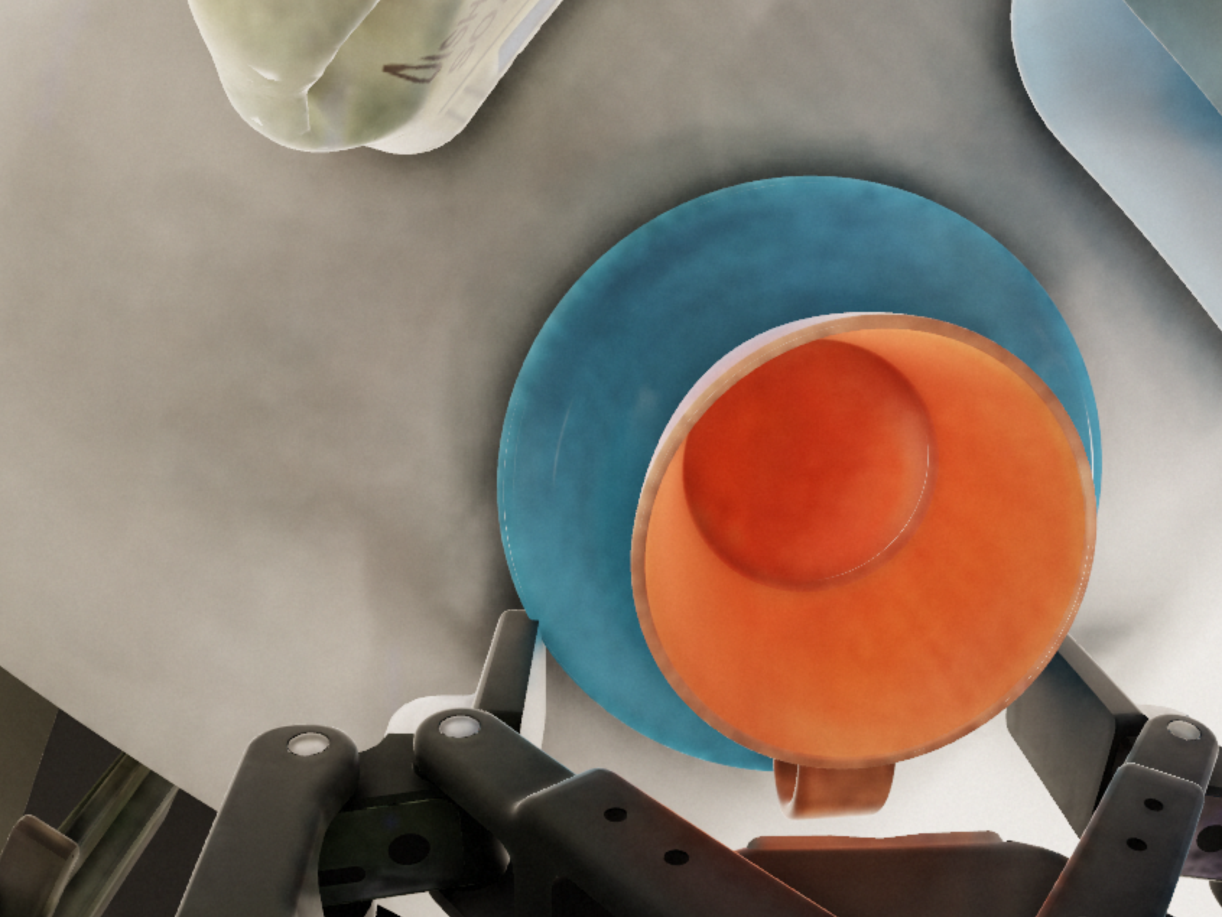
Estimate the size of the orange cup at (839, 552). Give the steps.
Real size ≈ 5.8 cm
Endpoints: (674, 690), (1044, 382)
Apparent size = √((1044 − 674)² + (690 − 382)²) = 481 px
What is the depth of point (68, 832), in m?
0.190
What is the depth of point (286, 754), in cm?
10.6
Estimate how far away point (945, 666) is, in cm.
12.8
